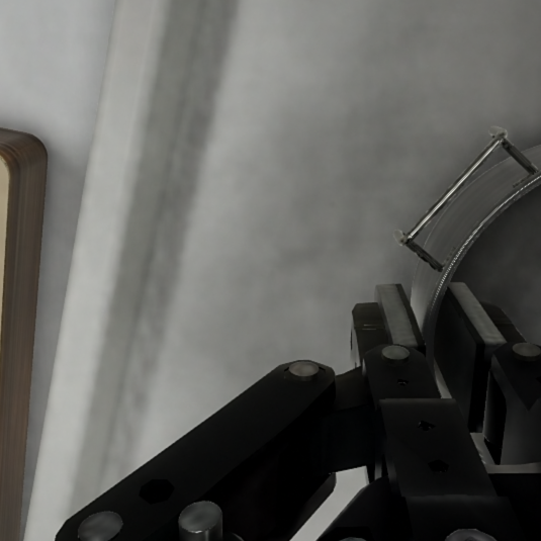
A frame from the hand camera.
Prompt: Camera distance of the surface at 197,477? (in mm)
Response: 93 millimetres

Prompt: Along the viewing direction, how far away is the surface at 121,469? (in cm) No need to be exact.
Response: 22 centimetres

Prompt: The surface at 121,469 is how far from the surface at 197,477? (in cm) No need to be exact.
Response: 14 centimetres

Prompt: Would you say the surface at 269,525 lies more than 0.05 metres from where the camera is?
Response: yep

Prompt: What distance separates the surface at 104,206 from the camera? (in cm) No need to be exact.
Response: 16 centimetres

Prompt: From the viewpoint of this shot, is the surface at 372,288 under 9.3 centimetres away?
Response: nope

